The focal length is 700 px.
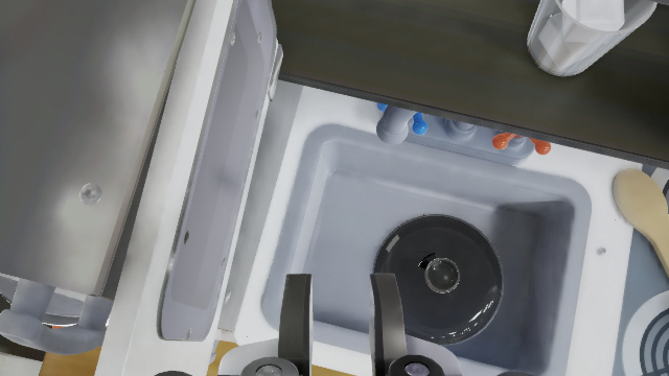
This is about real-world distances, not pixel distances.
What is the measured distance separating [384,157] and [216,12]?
37.4 cm

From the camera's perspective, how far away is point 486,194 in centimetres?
64.6

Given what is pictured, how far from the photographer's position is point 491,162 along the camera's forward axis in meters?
0.61

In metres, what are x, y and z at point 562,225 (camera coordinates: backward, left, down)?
(-0.609, -0.200, 0.032)

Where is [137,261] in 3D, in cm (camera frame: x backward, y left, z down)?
(-23.4, 6.6, 2.5)

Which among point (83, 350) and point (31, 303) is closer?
point (31, 303)

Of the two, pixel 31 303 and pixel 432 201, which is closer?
pixel 31 303

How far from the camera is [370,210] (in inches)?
26.45

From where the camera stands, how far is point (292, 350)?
0.15 metres

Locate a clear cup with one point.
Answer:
(546,45)

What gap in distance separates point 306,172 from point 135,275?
0.38 meters

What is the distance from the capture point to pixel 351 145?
0.61m

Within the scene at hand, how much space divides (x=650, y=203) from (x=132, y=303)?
496 mm

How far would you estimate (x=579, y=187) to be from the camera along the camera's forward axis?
602mm

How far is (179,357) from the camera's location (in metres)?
0.30

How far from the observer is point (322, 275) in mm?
658

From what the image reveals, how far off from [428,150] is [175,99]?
0.39m

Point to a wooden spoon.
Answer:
(642, 201)

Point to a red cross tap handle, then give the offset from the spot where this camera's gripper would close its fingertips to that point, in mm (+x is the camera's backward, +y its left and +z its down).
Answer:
(498, 140), offset (-362, -127, -69)

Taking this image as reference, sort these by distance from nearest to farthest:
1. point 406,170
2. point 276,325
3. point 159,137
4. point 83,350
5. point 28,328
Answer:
point 159,137 < point 28,328 < point 83,350 < point 276,325 < point 406,170
